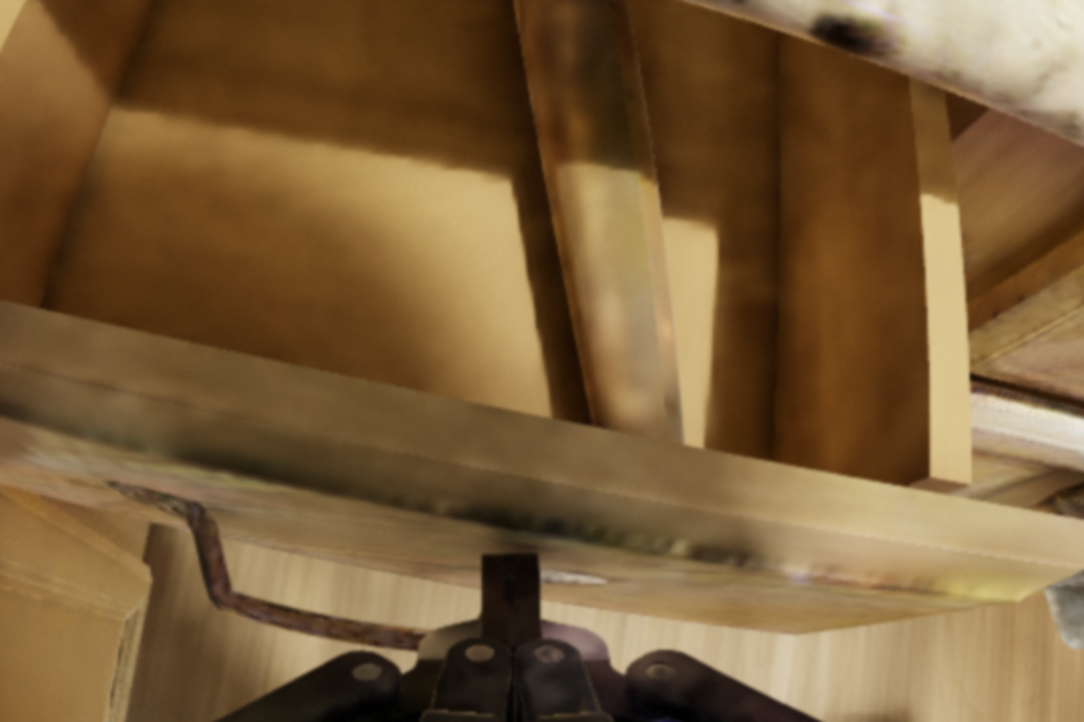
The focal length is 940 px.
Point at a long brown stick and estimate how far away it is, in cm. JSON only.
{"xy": [619, 231], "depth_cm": 26.3}
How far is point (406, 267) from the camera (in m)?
0.287
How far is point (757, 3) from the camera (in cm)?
15.5
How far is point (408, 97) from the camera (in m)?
0.308
